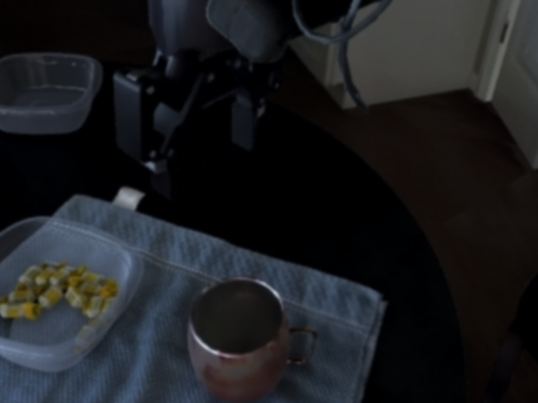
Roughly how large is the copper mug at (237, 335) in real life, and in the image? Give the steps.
True span ≈ 10.5 cm
Endpoints: (198, 294), (280, 379)
Span in pixels = √((280 − 198)² + (379 − 294)²) = 118 px
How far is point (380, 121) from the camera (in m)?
2.420
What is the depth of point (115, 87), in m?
0.419
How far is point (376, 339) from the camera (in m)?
0.686
